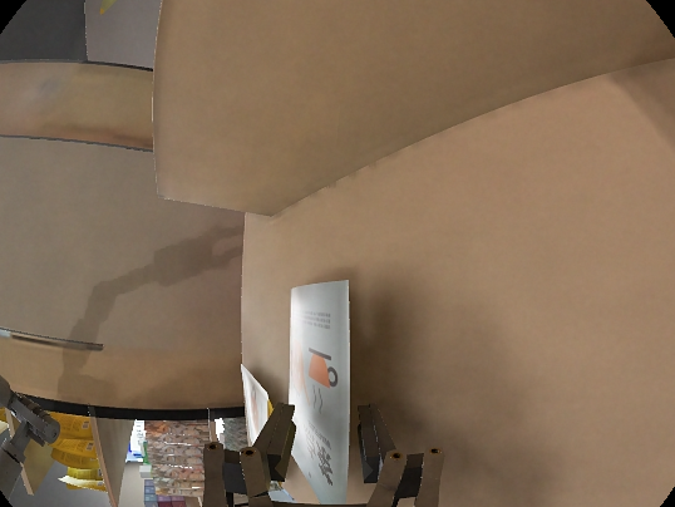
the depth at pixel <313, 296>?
192 mm.
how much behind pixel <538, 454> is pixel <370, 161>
144 mm.
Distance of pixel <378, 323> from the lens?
203 mm.
